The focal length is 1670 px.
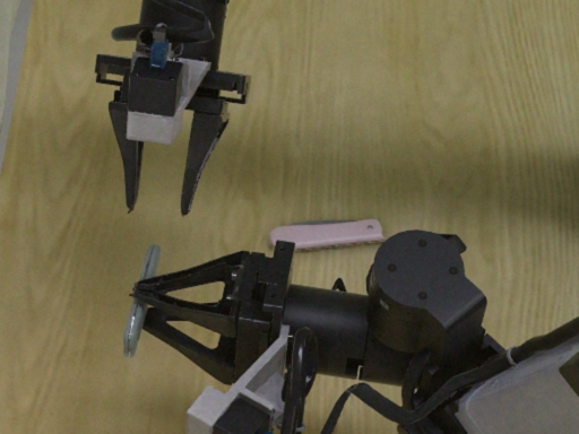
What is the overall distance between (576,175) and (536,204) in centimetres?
4.6

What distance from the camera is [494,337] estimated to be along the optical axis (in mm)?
1309

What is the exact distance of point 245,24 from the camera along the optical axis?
1.45 metres

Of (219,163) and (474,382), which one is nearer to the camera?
(474,382)

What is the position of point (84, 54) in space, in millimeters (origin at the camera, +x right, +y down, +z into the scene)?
(-175, -138, 1419)

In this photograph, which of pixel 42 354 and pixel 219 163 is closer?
pixel 42 354

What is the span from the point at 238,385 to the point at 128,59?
0.751 ft

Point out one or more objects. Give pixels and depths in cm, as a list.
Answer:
- pink folding knife [334, 231]: 133.6 cm
- grey folding knife [138, 321]: 110.4 cm

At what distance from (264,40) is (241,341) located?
42.5cm

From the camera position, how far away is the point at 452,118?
141.3cm

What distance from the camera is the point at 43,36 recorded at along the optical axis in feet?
4.68

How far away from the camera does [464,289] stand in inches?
40.30

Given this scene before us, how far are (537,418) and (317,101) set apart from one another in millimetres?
503

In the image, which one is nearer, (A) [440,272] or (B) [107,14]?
(A) [440,272]

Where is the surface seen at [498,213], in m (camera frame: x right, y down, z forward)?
(0.171, -0.003, 1.367)

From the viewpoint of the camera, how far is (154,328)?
44.31 inches

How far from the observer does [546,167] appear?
4.572ft

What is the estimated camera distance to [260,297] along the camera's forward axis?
109.4 centimetres
